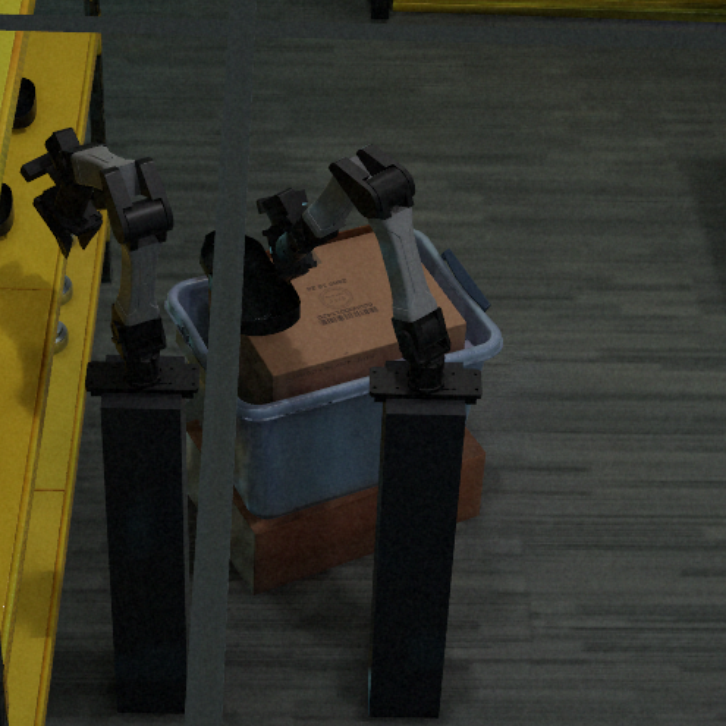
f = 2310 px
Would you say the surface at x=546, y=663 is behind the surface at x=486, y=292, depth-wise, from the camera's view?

No.

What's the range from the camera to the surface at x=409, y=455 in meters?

4.12 m.

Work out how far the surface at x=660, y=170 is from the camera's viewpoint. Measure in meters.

5.99 m.

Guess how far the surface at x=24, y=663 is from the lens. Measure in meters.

4.38 m.

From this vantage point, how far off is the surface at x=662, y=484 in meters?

5.13 m.

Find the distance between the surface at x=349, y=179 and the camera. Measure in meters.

3.92 m.

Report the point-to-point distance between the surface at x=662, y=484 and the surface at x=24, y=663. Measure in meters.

1.53 m.

